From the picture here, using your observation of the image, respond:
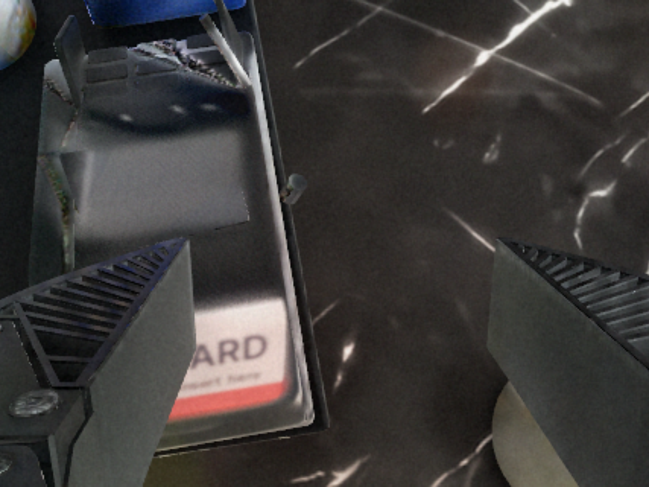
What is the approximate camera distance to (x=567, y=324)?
95 millimetres

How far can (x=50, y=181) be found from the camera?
7.87 inches

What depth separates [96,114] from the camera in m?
0.209

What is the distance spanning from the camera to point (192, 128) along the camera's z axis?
0.662 feet

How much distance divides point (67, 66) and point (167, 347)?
0.463 feet

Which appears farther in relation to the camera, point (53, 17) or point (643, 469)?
point (53, 17)

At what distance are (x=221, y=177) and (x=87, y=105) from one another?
63 mm

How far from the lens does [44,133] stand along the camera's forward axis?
21.0 cm

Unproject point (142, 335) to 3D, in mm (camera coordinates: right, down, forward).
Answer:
(-28, 14, 91)

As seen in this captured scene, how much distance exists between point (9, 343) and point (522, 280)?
8.8cm

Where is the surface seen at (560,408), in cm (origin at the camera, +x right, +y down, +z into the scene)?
(3.9, 2.7, 9.8)

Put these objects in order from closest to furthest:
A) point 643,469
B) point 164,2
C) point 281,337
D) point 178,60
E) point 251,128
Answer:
point 643,469, point 281,337, point 251,128, point 178,60, point 164,2

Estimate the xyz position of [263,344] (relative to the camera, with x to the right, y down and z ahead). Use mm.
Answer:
(-18, 30, 176)

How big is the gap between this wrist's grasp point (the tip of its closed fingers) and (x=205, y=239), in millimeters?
60

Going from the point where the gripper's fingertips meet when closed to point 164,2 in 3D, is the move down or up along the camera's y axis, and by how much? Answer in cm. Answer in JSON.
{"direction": "up", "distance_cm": 11.2}

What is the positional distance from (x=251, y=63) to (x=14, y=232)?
0.123 meters

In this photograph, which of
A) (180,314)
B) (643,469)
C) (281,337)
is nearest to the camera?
(643,469)

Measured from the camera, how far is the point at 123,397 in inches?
3.19

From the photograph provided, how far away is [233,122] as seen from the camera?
20.3 centimetres

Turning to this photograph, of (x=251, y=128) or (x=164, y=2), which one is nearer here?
(x=251, y=128)

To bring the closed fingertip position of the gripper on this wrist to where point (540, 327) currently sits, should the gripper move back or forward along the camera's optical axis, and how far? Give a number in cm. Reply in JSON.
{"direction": "back", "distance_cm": 3.4}

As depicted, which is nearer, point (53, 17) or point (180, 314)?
point (180, 314)

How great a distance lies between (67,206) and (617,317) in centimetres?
16.9

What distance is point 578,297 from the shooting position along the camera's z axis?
0.317ft

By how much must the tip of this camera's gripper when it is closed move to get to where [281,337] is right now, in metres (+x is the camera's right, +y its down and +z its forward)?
(-0.016, 0.019, 0.036)

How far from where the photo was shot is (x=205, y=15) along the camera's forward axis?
0.193 metres

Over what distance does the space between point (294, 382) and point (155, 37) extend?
17.2 centimetres
